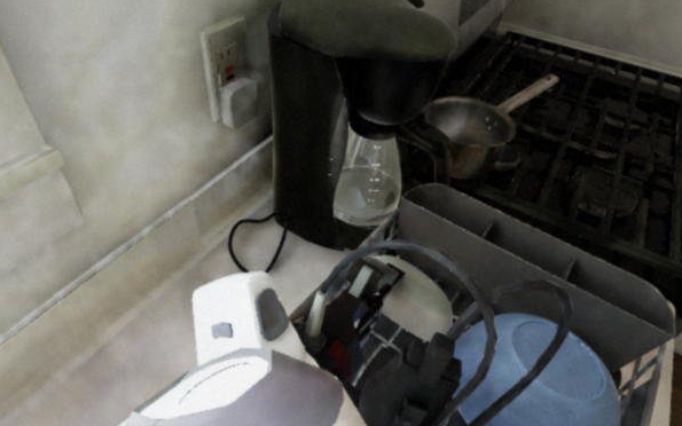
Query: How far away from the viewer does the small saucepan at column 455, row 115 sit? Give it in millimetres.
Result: 812
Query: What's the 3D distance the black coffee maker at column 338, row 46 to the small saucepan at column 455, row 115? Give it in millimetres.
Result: 420
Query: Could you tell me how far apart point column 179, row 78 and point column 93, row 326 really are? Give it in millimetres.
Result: 316
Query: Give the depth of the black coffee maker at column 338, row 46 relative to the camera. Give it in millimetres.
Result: 451
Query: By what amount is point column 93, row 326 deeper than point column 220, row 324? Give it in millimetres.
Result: 241
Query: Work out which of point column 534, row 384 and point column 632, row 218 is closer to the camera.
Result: point column 534, row 384
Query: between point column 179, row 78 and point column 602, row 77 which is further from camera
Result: point column 602, row 77
